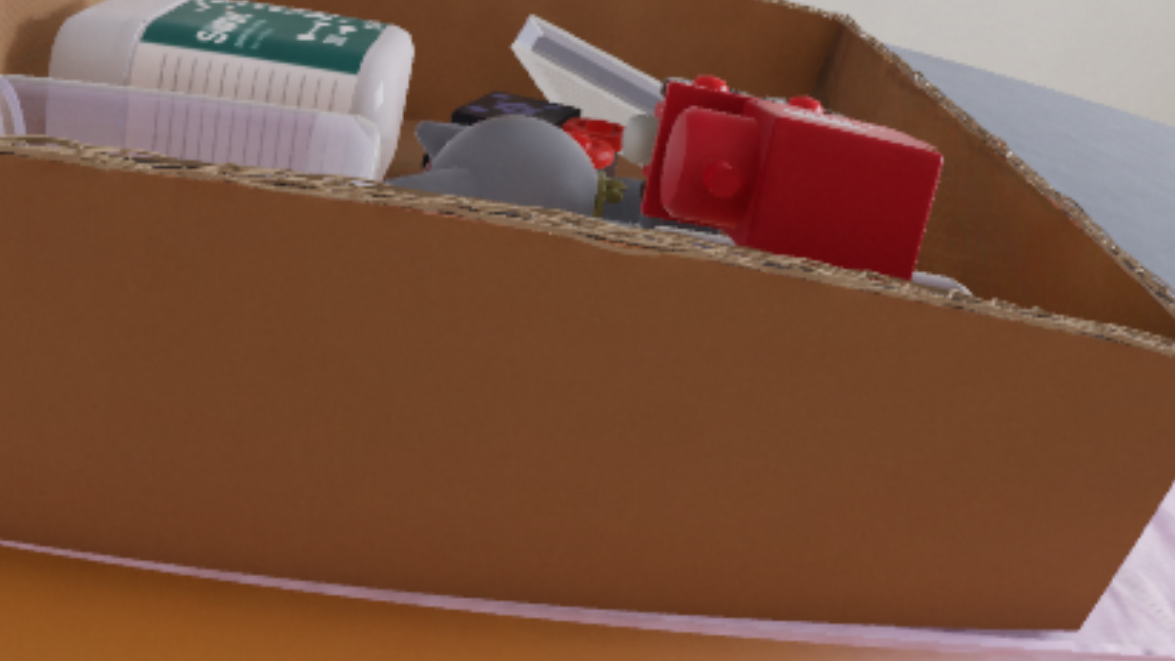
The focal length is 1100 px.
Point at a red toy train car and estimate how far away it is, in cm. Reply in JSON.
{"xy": [787, 170], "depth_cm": 19.6}
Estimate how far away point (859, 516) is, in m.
0.179
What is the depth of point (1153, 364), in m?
0.171
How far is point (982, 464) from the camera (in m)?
0.177
